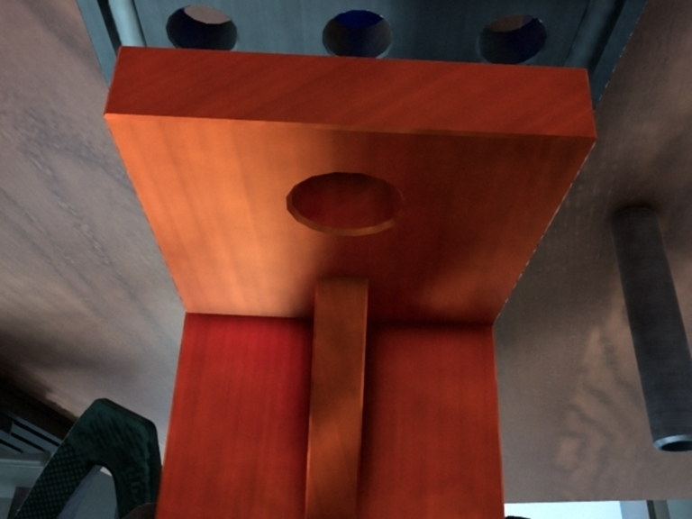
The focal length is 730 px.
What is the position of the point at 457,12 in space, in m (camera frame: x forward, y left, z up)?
(0.108, -0.017, 0.037)

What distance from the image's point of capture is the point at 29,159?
28.6 cm

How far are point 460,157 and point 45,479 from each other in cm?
16.0

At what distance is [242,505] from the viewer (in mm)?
83

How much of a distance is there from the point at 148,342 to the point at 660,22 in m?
0.335

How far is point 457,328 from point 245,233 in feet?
0.110

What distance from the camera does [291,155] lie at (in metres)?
0.062

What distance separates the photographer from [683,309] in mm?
397

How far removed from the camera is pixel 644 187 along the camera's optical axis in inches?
11.74

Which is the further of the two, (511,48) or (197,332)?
(511,48)

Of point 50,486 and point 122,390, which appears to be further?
point 122,390

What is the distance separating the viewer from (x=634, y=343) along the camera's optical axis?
0.289 meters

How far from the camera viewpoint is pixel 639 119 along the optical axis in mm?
262

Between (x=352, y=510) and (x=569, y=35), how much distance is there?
7.7 cm

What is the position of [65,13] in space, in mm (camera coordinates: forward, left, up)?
(222, 86, 75)

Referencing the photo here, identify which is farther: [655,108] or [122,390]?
[122,390]

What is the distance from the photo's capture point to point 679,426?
0.860ft
